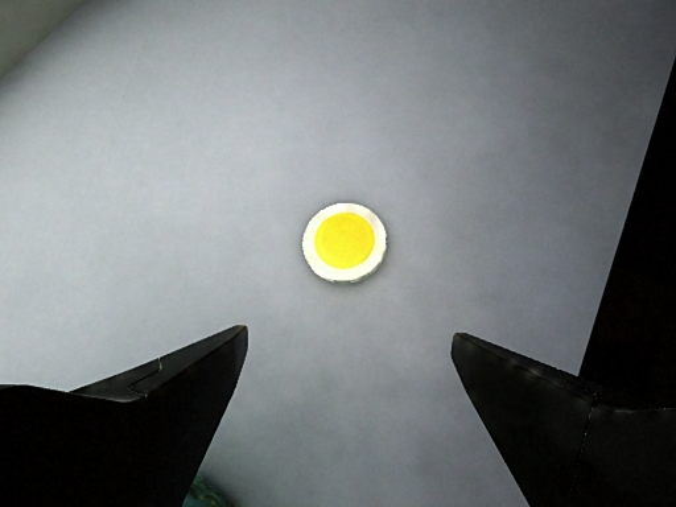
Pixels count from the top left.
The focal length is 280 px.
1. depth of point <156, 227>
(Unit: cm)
Approximately 22.4 centimeters
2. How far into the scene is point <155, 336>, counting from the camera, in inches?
Approximately 7.6 inches
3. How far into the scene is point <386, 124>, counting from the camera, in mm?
Approximately 229 millimeters
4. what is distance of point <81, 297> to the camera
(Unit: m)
Approximately 0.211 meters
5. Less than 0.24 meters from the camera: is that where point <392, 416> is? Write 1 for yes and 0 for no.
1
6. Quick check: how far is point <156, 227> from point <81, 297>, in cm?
Approximately 7.3 centimeters
